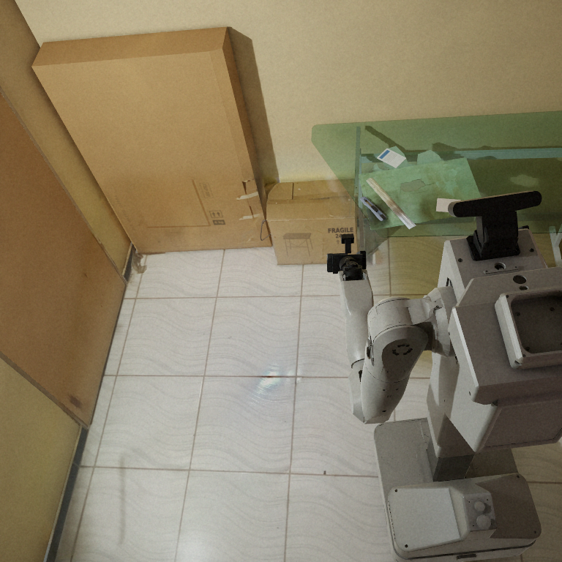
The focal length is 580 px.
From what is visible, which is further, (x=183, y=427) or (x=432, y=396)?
(x=183, y=427)

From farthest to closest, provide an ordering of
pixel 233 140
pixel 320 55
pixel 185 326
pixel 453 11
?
1. pixel 185 326
2. pixel 233 140
3. pixel 320 55
4. pixel 453 11

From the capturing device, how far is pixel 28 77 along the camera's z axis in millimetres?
2292

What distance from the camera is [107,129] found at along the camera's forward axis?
8.213 ft

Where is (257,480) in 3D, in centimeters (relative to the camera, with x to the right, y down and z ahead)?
(-9.9, 85.5, 247.6)

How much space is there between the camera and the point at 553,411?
1092mm

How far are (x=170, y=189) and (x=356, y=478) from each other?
1.58 m

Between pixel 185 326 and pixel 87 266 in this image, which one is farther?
pixel 185 326

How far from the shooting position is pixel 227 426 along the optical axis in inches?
103.45

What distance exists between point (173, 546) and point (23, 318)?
1106 millimetres

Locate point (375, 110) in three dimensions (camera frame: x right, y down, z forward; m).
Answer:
(0.410, -0.746, 2.518)

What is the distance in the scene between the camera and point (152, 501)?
2487 millimetres

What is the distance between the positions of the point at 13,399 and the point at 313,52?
69.82 inches

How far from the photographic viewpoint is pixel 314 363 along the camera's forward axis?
274.5 cm

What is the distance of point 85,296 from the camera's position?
271.3 cm

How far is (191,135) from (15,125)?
0.70m

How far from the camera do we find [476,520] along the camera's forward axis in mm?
1701
